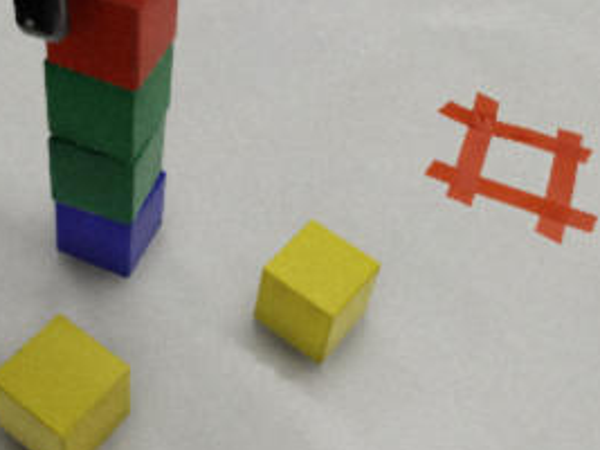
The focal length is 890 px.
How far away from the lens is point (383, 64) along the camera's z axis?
27.66 inches

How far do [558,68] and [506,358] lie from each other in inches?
11.51

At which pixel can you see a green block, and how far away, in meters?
(122, 203), 0.483 meters

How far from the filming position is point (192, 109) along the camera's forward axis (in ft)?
2.089

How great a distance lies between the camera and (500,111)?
688mm

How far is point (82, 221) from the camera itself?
508mm

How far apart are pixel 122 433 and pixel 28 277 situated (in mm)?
115

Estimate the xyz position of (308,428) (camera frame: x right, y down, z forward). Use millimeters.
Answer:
(4, 110, 494)

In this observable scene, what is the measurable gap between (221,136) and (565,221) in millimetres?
244

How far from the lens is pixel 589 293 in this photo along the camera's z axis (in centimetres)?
58.7

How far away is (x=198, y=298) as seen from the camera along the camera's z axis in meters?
0.535

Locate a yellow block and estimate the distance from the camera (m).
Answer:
(64,406), 0.425 m

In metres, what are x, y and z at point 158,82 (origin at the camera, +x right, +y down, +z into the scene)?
(-0.073, -0.074, 0.452)

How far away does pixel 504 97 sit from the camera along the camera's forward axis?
699 millimetres

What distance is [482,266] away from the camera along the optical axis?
587 millimetres

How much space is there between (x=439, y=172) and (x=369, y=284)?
0.154 m
